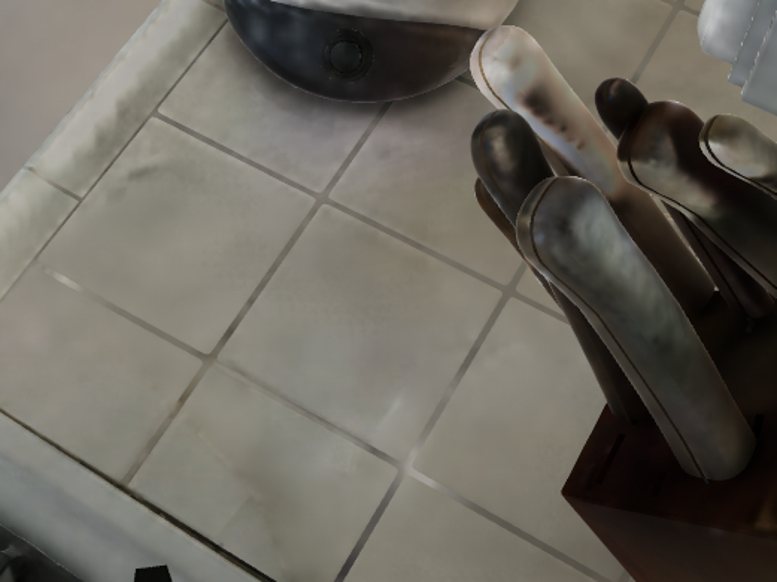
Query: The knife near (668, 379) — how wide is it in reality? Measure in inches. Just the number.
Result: 1.0
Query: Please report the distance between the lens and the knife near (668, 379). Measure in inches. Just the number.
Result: 17.8
